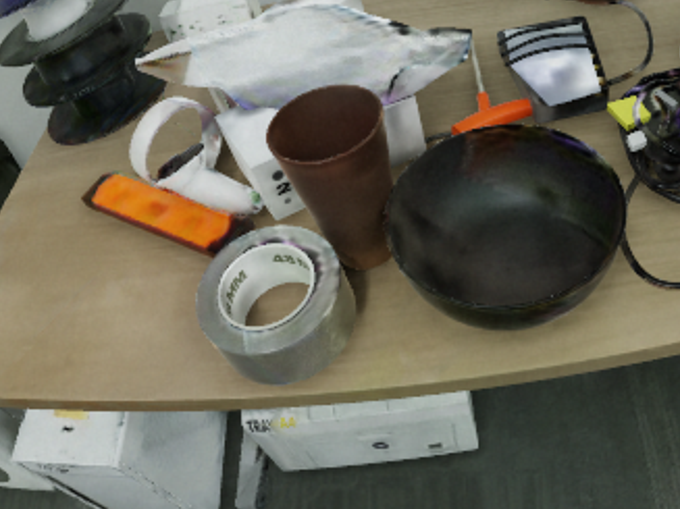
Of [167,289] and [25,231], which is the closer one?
[167,289]

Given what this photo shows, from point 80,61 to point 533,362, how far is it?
60.8cm

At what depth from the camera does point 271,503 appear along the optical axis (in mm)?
1127

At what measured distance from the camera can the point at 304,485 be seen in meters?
1.14

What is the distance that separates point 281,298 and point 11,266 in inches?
13.36

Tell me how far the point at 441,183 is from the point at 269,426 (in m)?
0.68

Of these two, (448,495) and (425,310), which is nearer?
(425,310)

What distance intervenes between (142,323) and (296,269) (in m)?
0.15

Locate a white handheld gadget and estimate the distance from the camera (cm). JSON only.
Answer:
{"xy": [192, 169], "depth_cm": 54.5}

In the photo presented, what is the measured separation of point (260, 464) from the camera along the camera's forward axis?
1.16 meters

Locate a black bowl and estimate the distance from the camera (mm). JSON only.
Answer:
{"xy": [522, 208], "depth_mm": 475}

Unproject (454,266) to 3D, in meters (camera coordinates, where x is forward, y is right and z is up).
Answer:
(0.463, 0.087, -0.010)

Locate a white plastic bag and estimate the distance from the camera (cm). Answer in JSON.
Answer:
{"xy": [381, 61], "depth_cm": 51.6}

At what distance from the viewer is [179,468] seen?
1.01 m

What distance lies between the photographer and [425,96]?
607 mm

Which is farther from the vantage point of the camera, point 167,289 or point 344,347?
point 167,289

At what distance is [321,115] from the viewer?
0.44 meters

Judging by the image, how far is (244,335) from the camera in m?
0.42

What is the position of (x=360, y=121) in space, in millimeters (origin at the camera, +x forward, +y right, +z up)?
(442, 15, 98)

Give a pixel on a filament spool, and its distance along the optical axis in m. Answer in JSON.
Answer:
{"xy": [102, 61], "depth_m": 0.693}

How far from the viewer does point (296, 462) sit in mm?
1124
